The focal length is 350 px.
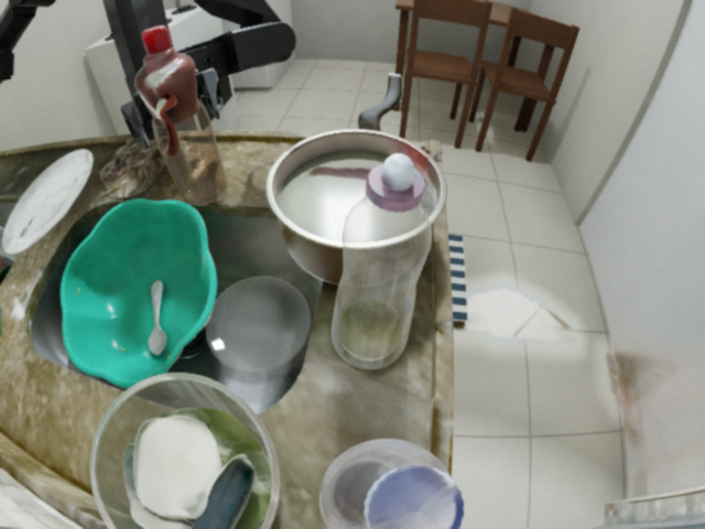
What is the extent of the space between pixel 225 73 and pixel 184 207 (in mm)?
340

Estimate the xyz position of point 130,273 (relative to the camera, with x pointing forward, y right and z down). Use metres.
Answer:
(0.485, -0.357, 0.015)

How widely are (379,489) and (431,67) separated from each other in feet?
6.641

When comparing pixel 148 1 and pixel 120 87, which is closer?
pixel 148 1

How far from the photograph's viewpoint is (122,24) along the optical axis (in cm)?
59.5

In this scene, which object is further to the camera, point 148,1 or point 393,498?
point 148,1

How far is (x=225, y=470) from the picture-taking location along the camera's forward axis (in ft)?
0.618

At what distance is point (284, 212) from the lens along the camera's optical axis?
0.351 meters

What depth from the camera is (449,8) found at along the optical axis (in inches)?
52.00

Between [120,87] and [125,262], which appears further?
[120,87]

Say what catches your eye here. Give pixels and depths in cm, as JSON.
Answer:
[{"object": "green bowl", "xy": [88, 293], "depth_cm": 43.7}, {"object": "white block", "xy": [176, 451], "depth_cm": 19.0}, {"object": "clear bottle", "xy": [362, 322], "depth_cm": 24.7}, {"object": "translucent white plate", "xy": [55, 196], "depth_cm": 41.1}, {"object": "red-capped bottle", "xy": [164, 84], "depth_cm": 28.8}]

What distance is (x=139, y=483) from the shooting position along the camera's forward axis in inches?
6.79

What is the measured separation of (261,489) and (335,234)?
23.4 cm

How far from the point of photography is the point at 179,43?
1.254 metres

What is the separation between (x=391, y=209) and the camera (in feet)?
0.548

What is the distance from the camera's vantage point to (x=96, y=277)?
0.452 metres

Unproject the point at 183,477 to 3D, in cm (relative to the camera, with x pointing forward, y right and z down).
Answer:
(18.0, -11.0, 13.8)

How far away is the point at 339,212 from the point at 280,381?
233mm
